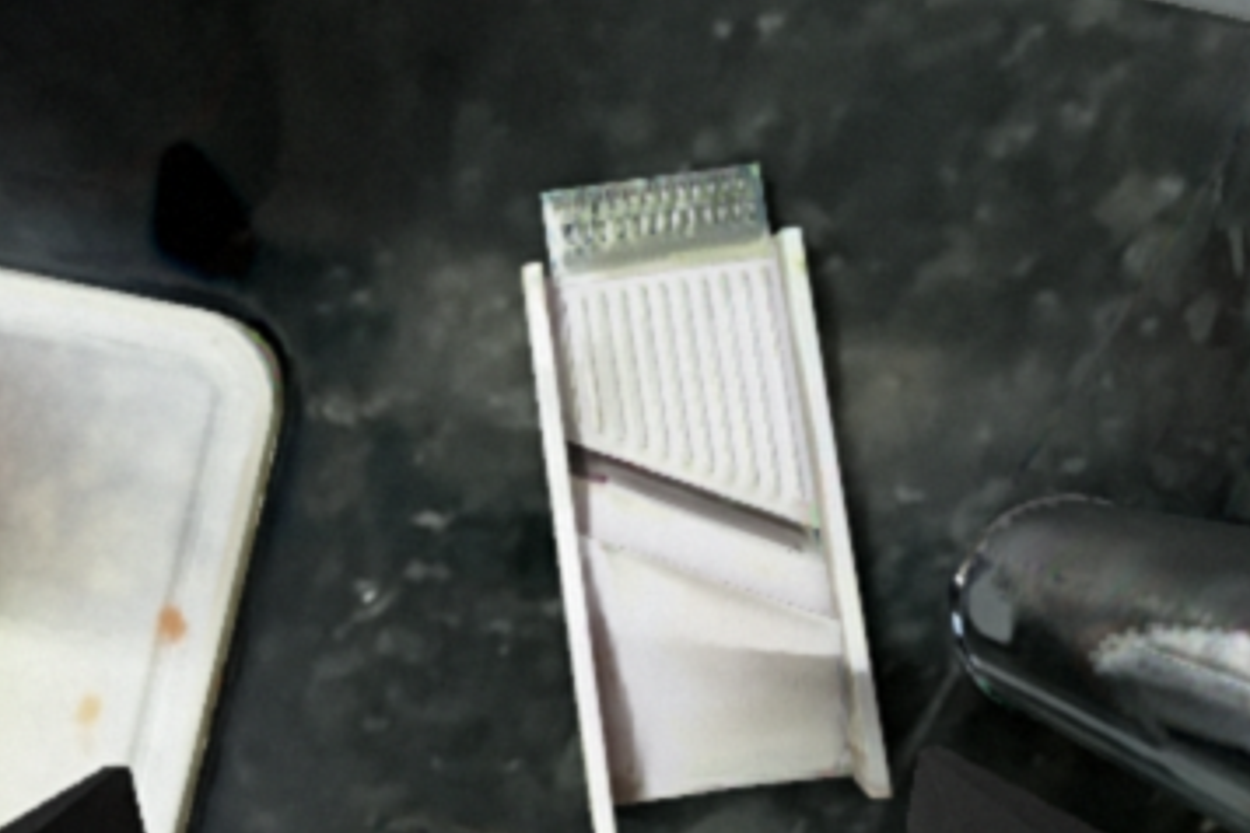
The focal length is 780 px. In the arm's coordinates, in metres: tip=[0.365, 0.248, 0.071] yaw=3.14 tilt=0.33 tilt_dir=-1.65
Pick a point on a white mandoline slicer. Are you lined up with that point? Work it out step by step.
White mandoline slicer: pixel (670, 509)
Where the gripper would land: (511, 566)
Offset right in the picture ≈ 0.050 m
Offset up in the picture ≈ 0.018 m
Picture right, in the arm's axes = (cos(yaw), sin(yaw)) = (cos(3.14), sin(3.14)) = (-1.000, 0.002)
Picture up, in the arm's axes = (-sin(yaw), cos(yaw)) = (-0.002, -1.000)
Move = offset right × picture right + offset up × picture up = 0.050 × (-1.000, 0.002) + 0.018 × (-0.002, -1.000) = (-0.050, -0.018) m
Goal = tip + move = (0.365, 0.248) + (-0.050, -0.018) = (0.315, 0.230) m
Distance to move = √((-0.050)² + (-0.018)²) = 0.053 m
Lined up (within 0.02 m)? 0.053 ≥ 0.02, so no
